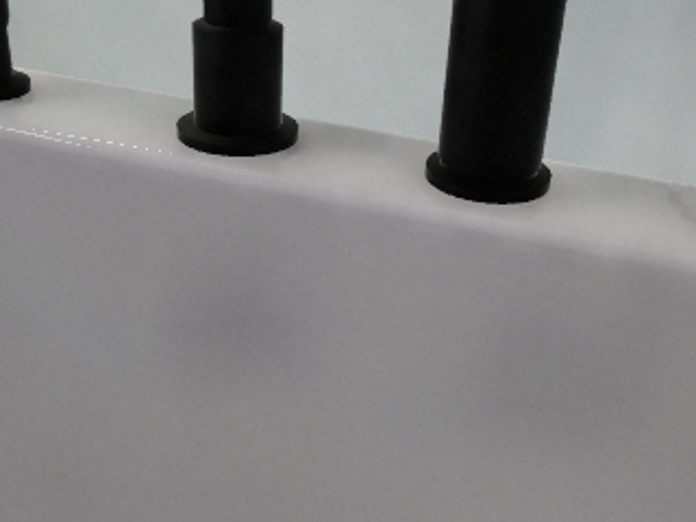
far object the spot at pixel (268, 105) vs the spot at pixel (555, 1): spot at pixel (268, 105)
lens-to-black tap knob at (505, 101) distance (centimeters): 31.6
the black gooseneck tub spout at (233, 79) ↔ the black tap knob at (505, 101) distance (centimeters): 9.8
